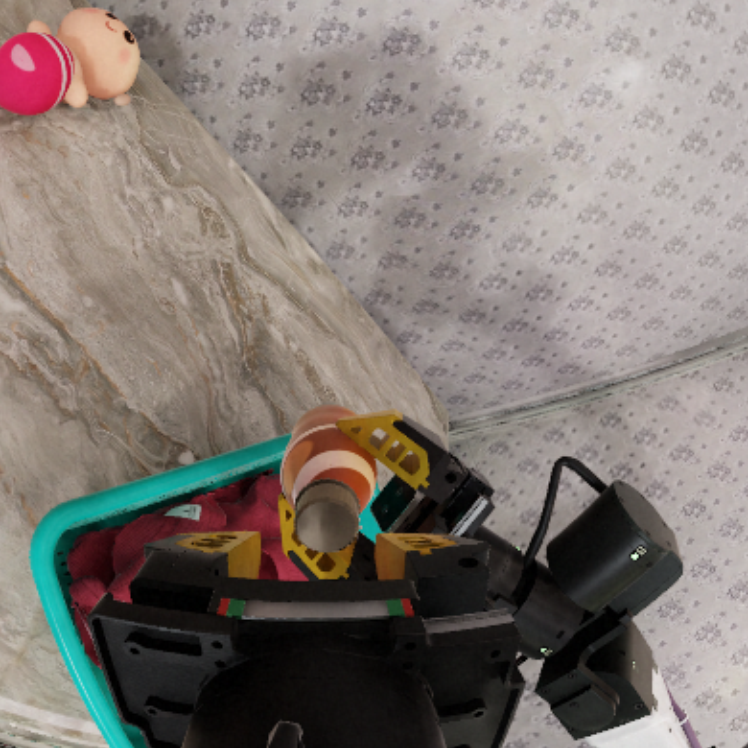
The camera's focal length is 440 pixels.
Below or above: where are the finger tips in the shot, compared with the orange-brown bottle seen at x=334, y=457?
below
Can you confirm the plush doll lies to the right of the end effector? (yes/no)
no
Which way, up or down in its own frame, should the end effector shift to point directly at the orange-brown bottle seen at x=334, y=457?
up
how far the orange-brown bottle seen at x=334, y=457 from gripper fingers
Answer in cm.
about 5.4 cm
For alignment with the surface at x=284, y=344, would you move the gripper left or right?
left
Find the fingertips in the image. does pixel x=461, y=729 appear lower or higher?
lower
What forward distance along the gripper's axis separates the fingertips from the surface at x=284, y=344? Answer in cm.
about 40.9 cm
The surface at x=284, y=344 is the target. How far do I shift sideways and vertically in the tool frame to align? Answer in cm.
left: 4.8 cm, up: 6.3 cm
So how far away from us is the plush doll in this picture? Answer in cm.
about 31.2 cm
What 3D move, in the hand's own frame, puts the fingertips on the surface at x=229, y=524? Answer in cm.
left: 8.0 cm, down: 8.3 cm, forward: 17.9 cm
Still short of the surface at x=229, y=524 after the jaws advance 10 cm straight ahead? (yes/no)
yes
